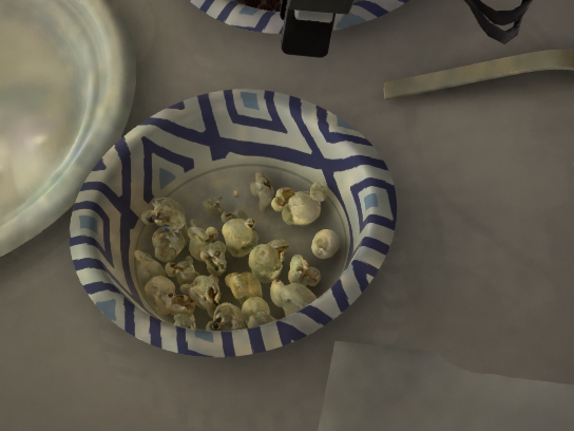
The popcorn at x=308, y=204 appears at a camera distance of 46.7 in.
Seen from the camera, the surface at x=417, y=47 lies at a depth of 49.2 in.
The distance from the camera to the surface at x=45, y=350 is 46.2 in.
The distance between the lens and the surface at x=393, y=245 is 46.5 in.
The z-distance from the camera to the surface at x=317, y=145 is 46.8 in.
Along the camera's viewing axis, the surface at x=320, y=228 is 46.9 in out.
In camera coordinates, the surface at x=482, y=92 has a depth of 48.3 in.
